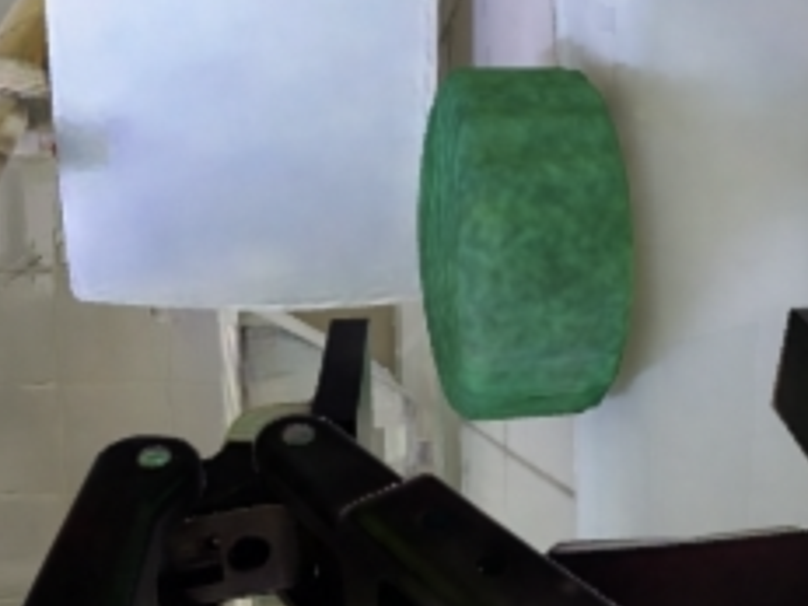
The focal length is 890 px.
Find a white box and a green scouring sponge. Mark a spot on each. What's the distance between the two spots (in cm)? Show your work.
White box: pixel (204, 8), depth ≈ 38.3 cm
Green scouring sponge: pixel (547, 341), depth ≈ 20.3 cm
Difference across the image ≈ 18.3 cm
Depth difference = 38.3 − 20.3 = 18.0 cm
Total distance = √(difference across the image² + depth difference²) = √(18.3² + 18.0²) = 25.7 cm
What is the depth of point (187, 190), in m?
0.41
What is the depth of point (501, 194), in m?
0.20
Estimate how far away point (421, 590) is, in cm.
8.2
